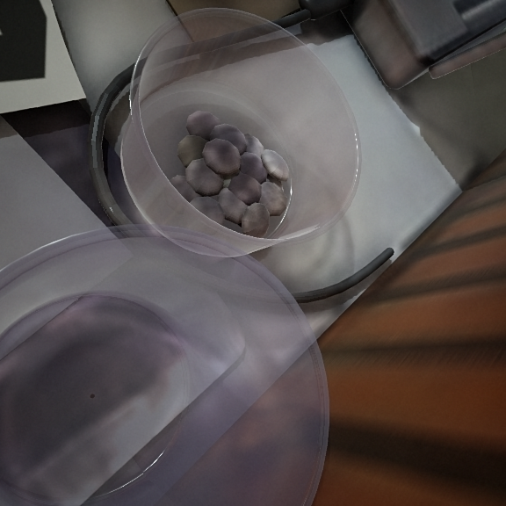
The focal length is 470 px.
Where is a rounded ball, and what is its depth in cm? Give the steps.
Pixel: (194, 161)
Edge pixels: (180, 141), (204, 196)
Size in pixels = sqrt((204 - 180)**2 + (196 - 141)**2) = 60 px
Real size ~ 1.7 cm
Depth = focal length * real size / size in pixels = 470 * 1.7 / 60 = 13.3 cm
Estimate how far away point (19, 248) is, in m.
0.110
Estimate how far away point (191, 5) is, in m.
0.149
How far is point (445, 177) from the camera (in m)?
0.200
